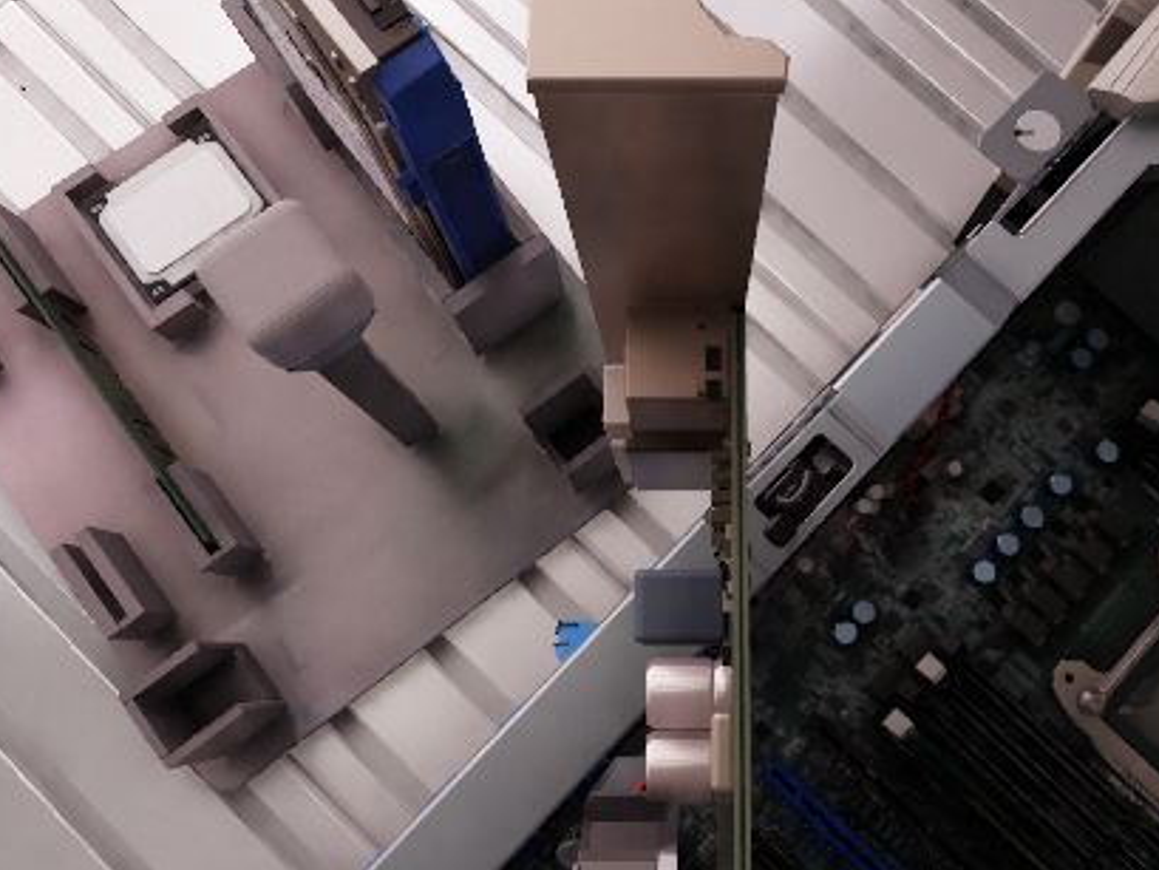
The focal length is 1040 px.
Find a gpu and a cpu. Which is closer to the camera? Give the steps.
Gpu: pixel (698, 92), depth: about 7.6 cm
Cpu: pixel (154, 225), depth: about 36.6 cm
Comparison: 7.6 < 36.6
Closer: gpu
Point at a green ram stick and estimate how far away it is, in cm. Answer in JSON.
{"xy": [92, 364], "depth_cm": 34.6}
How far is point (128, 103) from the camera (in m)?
0.39
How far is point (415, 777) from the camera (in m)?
0.36
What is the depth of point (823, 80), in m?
0.41
